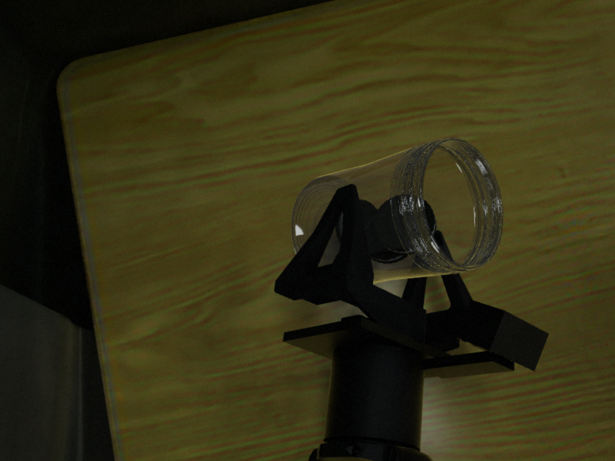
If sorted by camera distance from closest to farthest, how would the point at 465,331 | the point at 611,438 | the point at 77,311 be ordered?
the point at 465,331, the point at 611,438, the point at 77,311

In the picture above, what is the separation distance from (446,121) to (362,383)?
26.8 centimetres

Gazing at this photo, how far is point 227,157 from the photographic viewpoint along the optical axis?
632 mm

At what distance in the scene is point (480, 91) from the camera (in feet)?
2.073

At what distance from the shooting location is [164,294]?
611mm

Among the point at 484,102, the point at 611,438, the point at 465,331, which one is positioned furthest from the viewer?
the point at 484,102

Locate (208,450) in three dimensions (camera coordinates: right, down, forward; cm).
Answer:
(-7.4, 16.6, 58.5)

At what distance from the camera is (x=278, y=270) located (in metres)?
0.610

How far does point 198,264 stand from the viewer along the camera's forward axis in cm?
61.5

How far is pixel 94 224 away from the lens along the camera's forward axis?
2.056 feet

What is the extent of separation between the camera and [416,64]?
0.640 metres

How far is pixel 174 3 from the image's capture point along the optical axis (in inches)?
23.54

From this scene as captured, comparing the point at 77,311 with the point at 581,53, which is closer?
the point at 581,53

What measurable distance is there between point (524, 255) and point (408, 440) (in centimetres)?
22.4

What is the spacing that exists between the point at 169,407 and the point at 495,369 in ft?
0.914

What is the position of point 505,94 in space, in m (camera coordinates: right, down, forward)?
(0.163, -0.112, 0.630)

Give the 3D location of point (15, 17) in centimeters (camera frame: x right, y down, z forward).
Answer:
(-21.0, -15.3, 55.6)

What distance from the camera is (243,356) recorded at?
598 millimetres

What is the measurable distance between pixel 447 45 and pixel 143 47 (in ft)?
0.845

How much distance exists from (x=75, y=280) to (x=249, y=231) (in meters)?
0.248

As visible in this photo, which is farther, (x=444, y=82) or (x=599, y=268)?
(x=444, y=82)

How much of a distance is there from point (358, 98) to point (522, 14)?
15.6cm

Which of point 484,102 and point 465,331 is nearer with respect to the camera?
point 465,331
